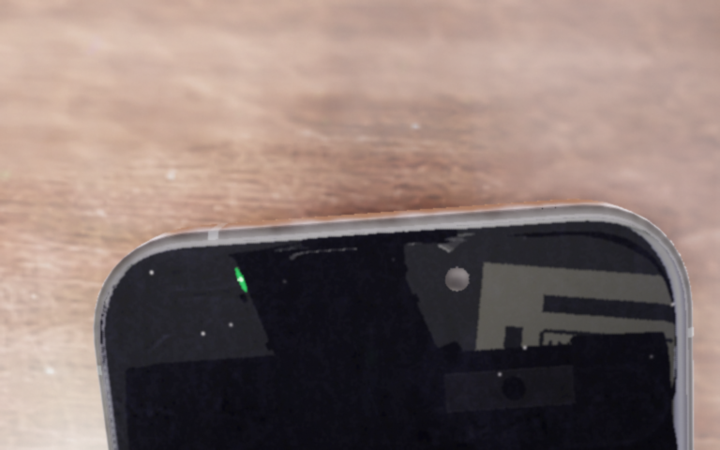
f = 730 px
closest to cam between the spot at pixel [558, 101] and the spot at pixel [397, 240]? the spot at pixel [397, 240]
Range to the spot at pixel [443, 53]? 12.0 centimetres
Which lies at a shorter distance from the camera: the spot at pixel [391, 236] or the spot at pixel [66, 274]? the spot at pixel [391, 236]
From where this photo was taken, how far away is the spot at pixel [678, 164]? 12.3 centimetres
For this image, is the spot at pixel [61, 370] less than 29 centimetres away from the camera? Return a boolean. true
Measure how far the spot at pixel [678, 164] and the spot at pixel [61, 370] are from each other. 11.3 centimetres
